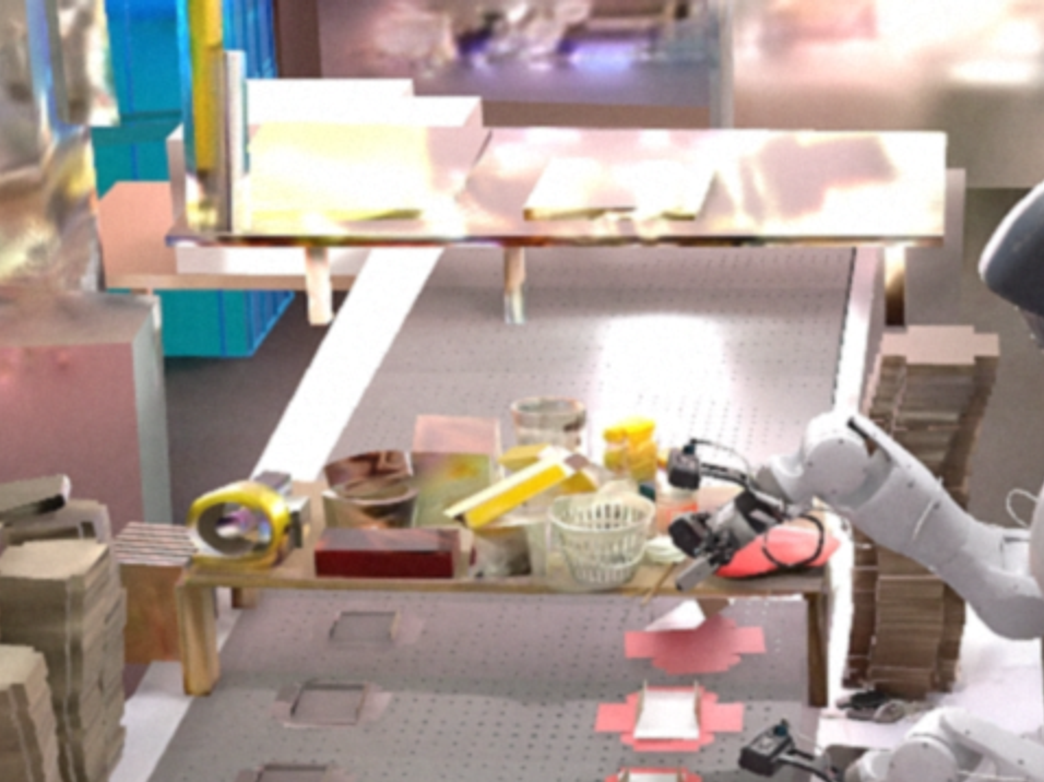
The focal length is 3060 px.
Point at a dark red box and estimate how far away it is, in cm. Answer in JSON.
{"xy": [376, 551], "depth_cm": 405.0}
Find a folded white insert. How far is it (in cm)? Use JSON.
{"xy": [686, 719], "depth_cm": 403.1}
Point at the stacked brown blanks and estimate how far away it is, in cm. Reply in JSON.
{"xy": [920, 389], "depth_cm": 388.2}
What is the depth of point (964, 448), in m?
3.96
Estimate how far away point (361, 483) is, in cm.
419.9
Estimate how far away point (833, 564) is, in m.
4.33
